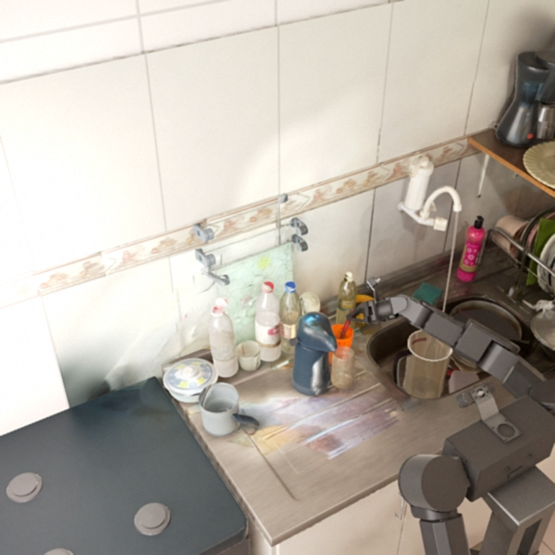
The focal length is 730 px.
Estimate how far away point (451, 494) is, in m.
1.61
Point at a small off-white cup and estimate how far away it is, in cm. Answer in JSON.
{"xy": [248, 353], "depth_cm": 231.9}
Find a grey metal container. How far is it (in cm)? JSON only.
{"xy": [226, 423], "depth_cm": 203.7}
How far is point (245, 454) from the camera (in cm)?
202.6
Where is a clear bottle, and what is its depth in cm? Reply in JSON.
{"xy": [269, 329], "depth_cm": 223.2}
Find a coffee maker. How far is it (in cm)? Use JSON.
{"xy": [540, 89], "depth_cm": 221.6}
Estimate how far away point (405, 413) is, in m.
2.17
